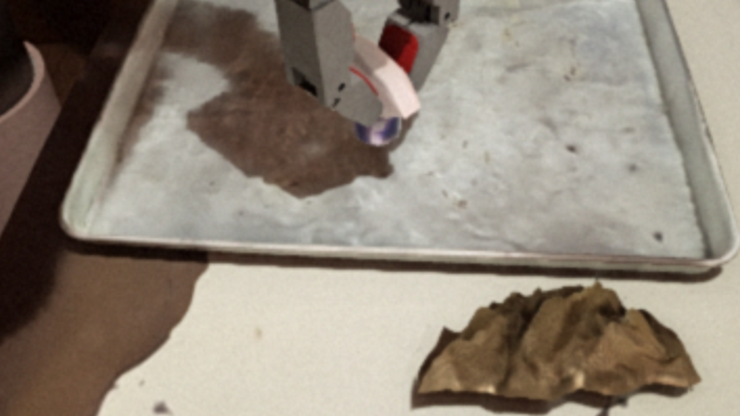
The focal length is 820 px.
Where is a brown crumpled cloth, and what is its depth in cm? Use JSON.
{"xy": [552, 335], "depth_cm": 45.9}
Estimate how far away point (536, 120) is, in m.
0.638
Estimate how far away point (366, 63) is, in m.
0.534
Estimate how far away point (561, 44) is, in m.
0.704
